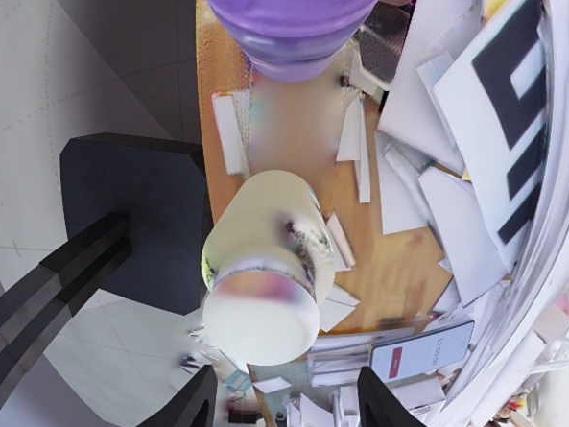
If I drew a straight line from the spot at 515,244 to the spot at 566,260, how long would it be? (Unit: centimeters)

7.2

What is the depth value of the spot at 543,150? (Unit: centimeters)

17.1

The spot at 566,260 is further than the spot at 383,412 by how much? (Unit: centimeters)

10.1

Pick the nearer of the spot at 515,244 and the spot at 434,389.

spot at 515,244

